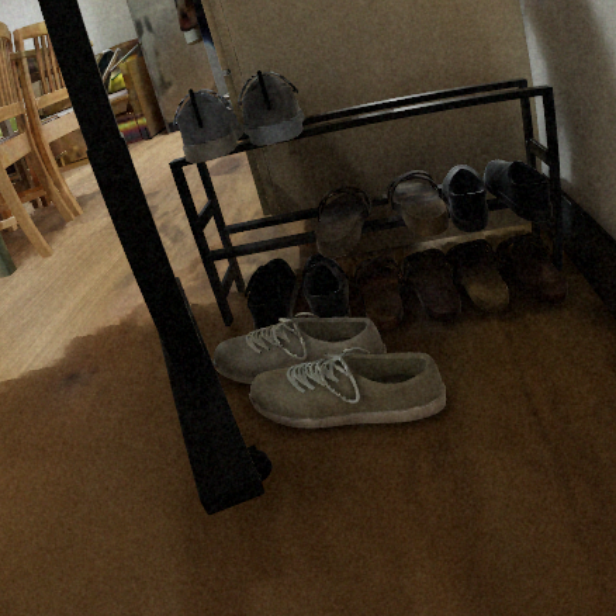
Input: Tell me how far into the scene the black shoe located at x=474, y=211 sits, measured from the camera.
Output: 70.4 centimeters
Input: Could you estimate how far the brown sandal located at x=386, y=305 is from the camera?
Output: 86.4 centimeters
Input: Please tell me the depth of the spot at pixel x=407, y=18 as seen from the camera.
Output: 83.5 centimeters
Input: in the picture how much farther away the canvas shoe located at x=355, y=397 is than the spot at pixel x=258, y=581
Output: 15.0 centimeters
